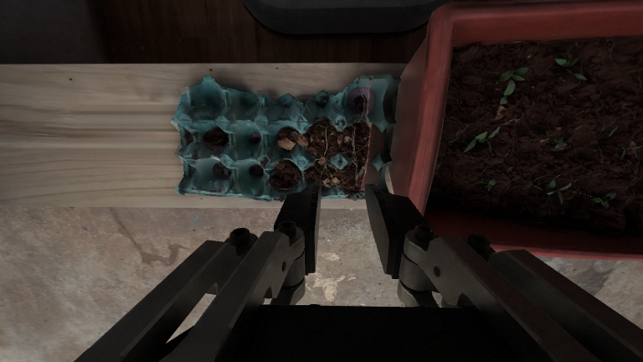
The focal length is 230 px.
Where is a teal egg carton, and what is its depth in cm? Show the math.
Position in the image: (242, 137)
Opposite edges: (180, 138), (388, 138)
Size in the image = 388 − 180 = 208 px
Real size ≈ 28.2 cm
Depth = focal length × real size ÷ size in the image = 230 × 28.2 ÷ 208 = 31.2 cm
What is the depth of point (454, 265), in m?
0.050
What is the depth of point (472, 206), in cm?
24.1
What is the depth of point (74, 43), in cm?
66.6
